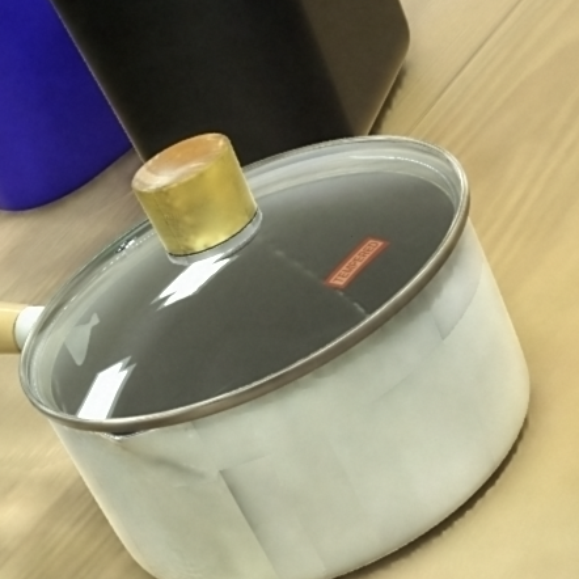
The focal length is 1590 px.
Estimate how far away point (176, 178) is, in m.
0.53
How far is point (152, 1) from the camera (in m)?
0.73
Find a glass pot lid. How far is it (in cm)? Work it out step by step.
Location: (125, 349)
Edge pixels: (18, 371), (451, 154)
Apparent span = sqrt((451 - 18)^2 + (371 - 154)^2) = 484 px
True span ≈ 17.0 cm
Depth = focal length * true span / apparent span = 1590 * 17.0 / 484 = 55.8 cm
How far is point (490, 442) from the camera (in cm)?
52.2
